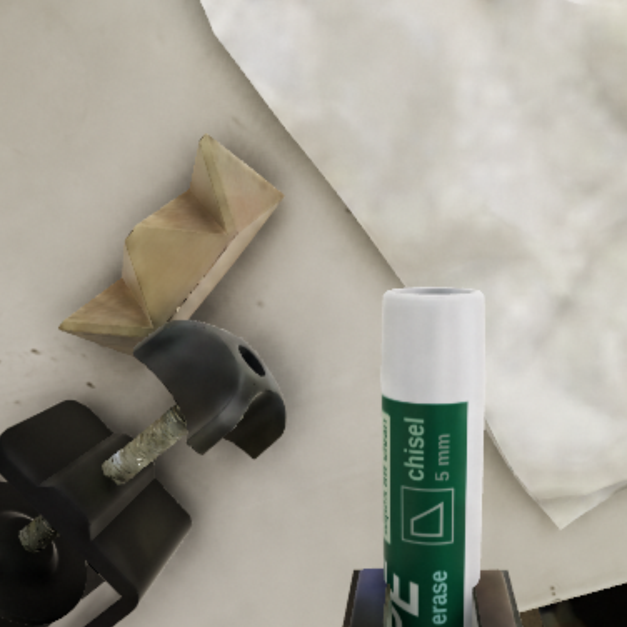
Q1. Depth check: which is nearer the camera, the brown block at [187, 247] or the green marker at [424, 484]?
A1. That's the green marker.

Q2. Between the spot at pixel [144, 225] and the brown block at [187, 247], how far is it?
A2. Straight line: 1.2 centimetres.

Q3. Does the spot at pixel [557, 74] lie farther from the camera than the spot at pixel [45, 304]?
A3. No.

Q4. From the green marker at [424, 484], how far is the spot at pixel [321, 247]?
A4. Approximately 10.9 centimetres.

